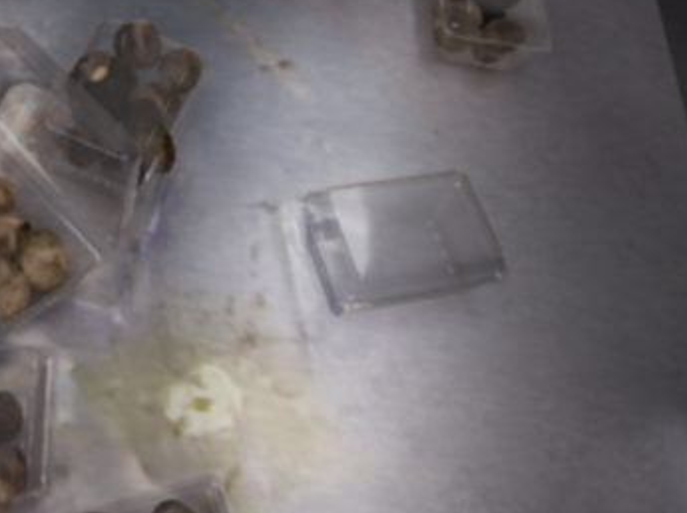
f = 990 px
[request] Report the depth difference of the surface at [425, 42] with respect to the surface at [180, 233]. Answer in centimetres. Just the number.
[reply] 20.4
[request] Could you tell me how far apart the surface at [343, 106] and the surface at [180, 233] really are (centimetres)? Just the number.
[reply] 22.5
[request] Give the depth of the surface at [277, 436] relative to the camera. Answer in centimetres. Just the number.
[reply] 76.3
